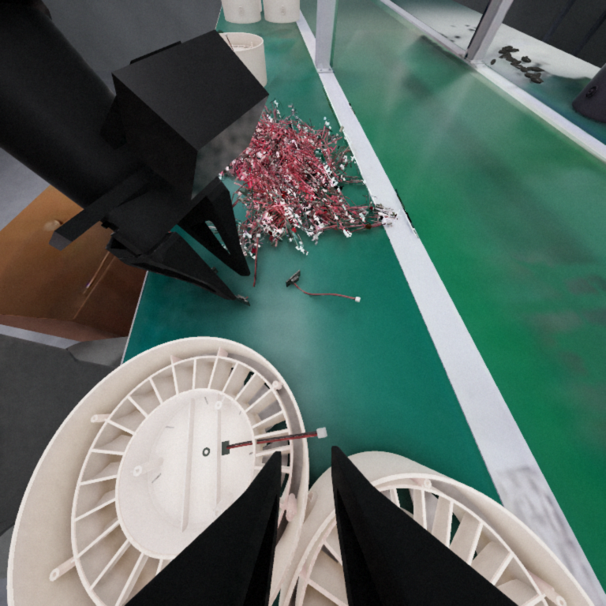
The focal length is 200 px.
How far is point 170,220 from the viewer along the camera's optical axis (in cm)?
11.5

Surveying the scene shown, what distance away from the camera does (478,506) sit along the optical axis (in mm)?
119

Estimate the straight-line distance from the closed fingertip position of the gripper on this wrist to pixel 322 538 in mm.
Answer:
50

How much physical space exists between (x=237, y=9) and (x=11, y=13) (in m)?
1.17

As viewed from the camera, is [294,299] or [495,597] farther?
[294,299]

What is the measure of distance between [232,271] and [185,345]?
0.12 metres

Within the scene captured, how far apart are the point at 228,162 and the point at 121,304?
83.0 centimetres

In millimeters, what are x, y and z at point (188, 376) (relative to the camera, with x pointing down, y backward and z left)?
(56, -152, 87)

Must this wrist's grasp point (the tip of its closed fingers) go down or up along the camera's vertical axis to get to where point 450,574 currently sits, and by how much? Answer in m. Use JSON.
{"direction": "up", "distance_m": 0.027}

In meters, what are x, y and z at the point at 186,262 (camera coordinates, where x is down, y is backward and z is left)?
(-0.025, -0.124, 0.073)

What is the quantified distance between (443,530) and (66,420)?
0.708 feet

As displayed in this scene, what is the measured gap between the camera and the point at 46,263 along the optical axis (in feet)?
2.05

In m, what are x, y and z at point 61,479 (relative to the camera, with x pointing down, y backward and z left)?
(0.098, -0.111, 0.135)

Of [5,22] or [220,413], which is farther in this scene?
[220,413]

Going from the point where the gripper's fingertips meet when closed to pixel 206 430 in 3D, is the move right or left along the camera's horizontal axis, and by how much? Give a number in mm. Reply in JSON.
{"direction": "left", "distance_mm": 72}

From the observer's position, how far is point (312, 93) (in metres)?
0.47

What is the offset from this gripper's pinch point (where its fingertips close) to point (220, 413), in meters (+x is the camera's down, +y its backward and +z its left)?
(0.009, -0.056, 0.063)

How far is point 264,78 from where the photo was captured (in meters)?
0.48

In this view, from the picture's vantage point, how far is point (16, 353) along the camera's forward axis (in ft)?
0.69

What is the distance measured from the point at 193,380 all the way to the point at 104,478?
0.06 metres

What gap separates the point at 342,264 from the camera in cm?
24.3

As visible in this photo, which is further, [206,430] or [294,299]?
[294,299]

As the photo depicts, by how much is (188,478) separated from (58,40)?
23.0 centimetres

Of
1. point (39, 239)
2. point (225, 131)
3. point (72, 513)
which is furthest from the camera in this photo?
point (39, 239)

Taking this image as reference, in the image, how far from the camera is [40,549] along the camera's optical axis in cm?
9.7

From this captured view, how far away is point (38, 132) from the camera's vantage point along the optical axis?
0.274 ft

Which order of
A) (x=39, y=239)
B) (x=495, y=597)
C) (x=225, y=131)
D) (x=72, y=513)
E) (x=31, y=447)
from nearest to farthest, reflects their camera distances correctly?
(x=495, y=597), (x=225, y=131), (x=72, y=513), (x=31, y=447), (x=39, y=239)
